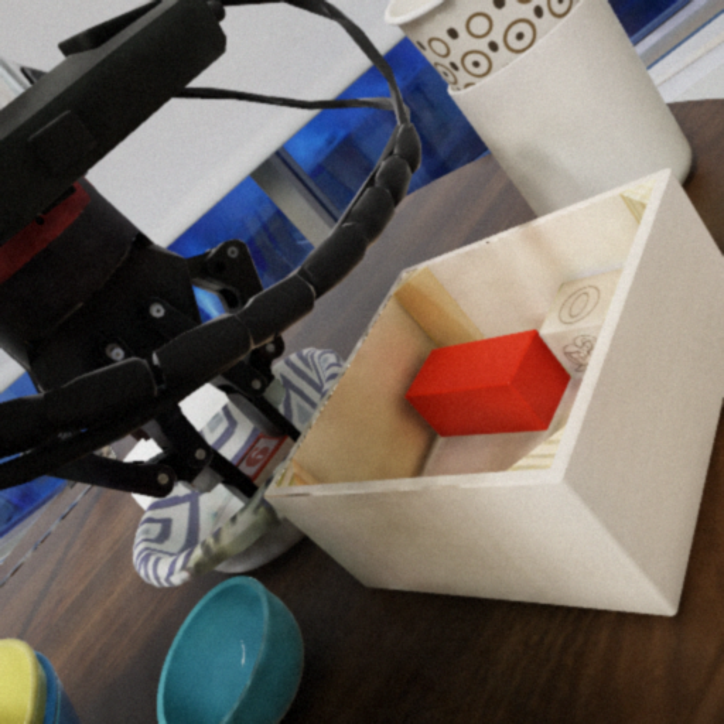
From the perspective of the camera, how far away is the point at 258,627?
298mm

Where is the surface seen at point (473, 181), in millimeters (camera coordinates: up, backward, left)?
(139, -551, -85)

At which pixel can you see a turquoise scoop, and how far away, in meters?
(205, 679), 0.292 meters

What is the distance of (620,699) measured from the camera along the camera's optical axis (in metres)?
0.191

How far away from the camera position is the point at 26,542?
67.5 centimetres

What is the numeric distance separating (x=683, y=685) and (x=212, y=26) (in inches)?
9.51

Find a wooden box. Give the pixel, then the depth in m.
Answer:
(546, 539), 0.195 m

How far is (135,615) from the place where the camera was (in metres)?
0.416

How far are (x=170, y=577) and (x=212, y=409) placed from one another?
8.35 inches

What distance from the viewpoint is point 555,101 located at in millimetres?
311

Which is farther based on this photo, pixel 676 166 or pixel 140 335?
pixel 676 166

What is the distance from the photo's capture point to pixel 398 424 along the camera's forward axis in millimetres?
314

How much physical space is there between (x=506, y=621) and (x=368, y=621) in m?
0.065

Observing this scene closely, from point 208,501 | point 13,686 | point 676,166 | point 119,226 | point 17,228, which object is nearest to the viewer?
point 17,228

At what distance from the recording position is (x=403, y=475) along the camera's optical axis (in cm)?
31.1

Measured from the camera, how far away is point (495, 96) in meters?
0.317

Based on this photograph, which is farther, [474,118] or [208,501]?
[208,501]

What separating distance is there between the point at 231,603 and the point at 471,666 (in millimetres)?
111

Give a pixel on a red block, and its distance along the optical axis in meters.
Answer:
(509, 400), 0.275 meters

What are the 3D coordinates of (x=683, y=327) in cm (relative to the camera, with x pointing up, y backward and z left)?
(1.1, -22.7, -10.2)
